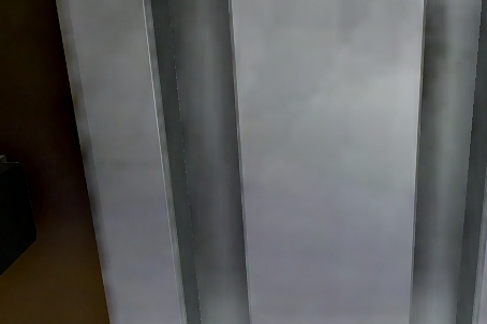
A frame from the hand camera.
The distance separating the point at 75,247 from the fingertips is 4.9 centimetres.
